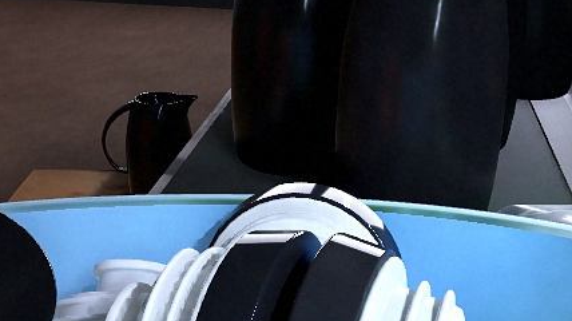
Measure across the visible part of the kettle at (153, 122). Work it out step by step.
True size ≈ 17.0 cm
Edges: (116, 170), (176, 93)
Size in pixels = √((176 − 116)² + (170 − 93)²) = 98 px
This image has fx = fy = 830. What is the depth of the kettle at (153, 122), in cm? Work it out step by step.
Depth = focal length × true size ÷ size in pixels = 830 × 17.0 ÷ 98 = 144.0 cm
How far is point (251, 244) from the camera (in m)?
0.218
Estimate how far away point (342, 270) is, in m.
0.205
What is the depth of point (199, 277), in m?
0.224
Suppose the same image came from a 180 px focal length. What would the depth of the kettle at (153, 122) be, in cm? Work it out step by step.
Depth = focal length × true size ÷ size in pixels = 180 × 17.0 ÷ 98 = 31.2 cm
